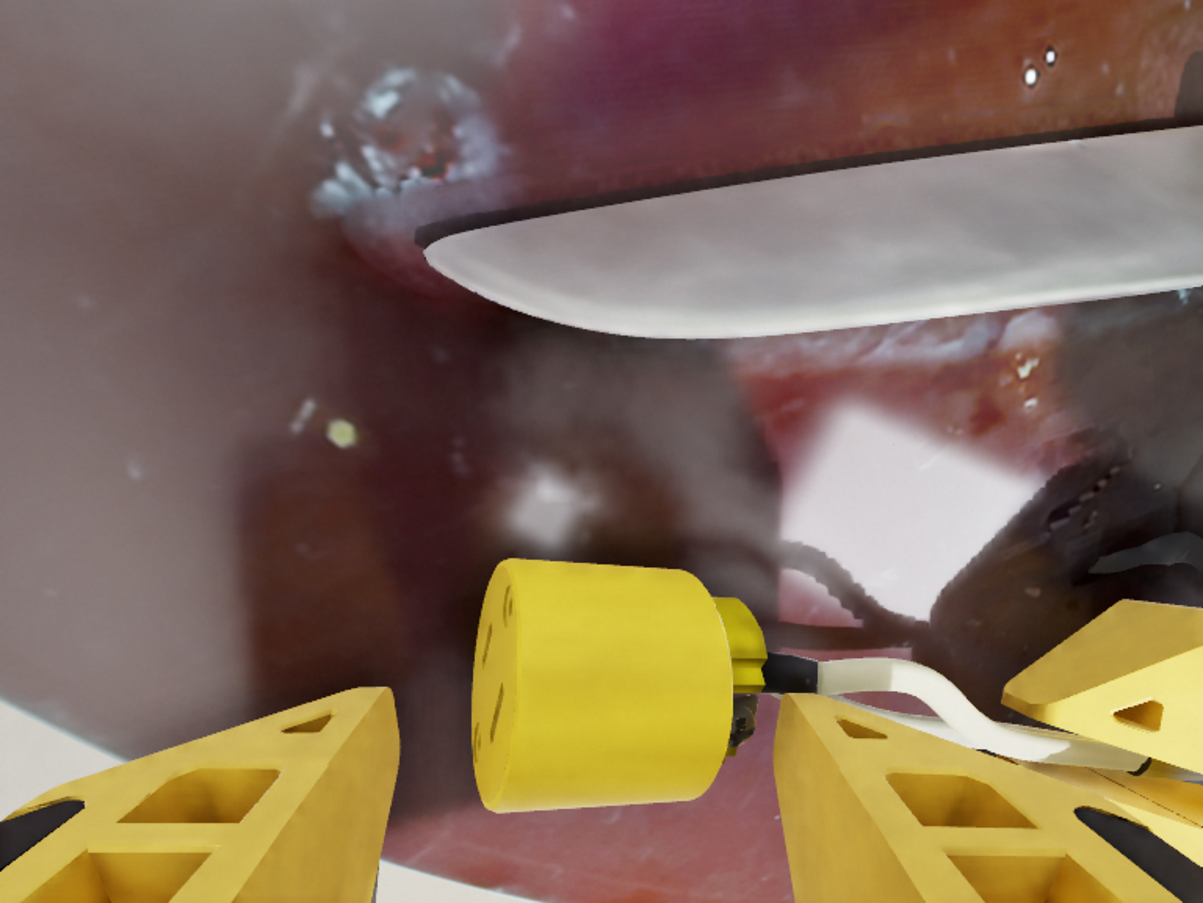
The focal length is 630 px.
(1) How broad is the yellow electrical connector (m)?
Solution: 0.04 metres
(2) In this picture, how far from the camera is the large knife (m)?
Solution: 0.09 metres
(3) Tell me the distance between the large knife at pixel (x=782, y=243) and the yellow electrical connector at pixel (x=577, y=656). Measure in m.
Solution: 0.06 metres
